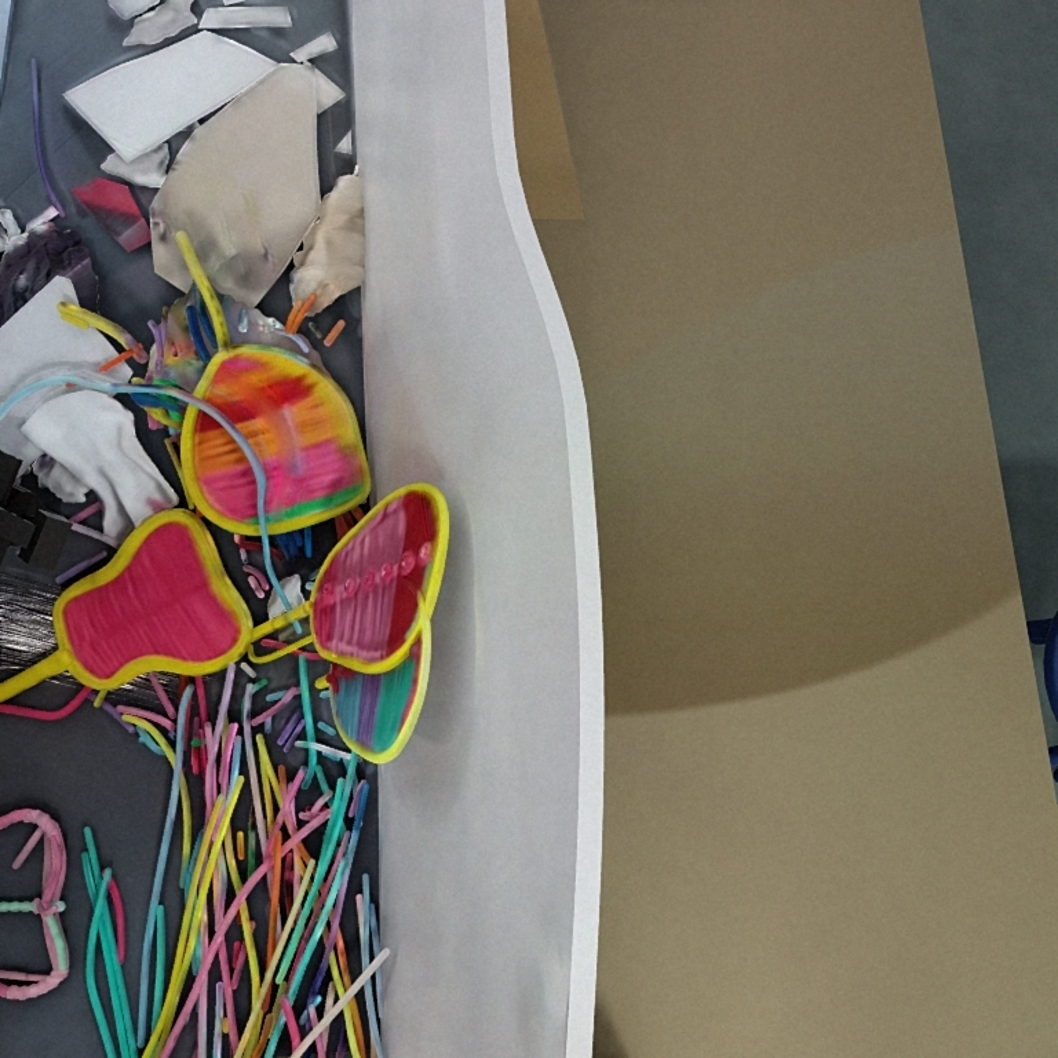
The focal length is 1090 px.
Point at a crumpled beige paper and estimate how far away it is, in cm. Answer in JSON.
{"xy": [339, 223], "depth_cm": 111.7}
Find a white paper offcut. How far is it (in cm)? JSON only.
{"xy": [131, 117], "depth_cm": 113.1}
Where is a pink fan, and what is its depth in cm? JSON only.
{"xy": [154, 602], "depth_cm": 100.0}
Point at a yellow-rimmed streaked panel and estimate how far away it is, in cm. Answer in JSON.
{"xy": [285, 438], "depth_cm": 102.8}
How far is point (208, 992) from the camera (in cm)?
94.8
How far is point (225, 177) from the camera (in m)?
1.12
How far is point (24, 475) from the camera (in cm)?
102.6
